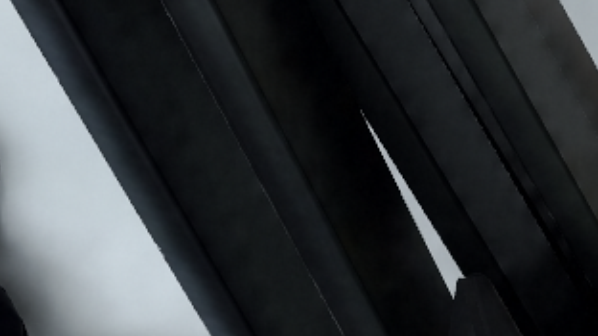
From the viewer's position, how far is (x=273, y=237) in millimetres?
139

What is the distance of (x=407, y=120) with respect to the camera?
0.142 metres

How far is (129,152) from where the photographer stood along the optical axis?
4.61 inches

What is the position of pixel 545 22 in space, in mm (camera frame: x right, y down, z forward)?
(32, -19, 170)

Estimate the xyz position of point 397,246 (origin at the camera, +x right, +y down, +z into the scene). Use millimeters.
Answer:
(10, 8, 137)

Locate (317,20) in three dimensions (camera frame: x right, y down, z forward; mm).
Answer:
(2, -16, 137)

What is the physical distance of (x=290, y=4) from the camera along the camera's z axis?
12.8cm

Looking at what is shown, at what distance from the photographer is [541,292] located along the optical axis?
16.3cm

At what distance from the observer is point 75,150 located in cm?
41.5

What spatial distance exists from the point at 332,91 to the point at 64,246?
0.319 meters

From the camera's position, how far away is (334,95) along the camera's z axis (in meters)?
0.132

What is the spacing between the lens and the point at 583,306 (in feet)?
0.591

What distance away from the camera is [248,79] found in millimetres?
112
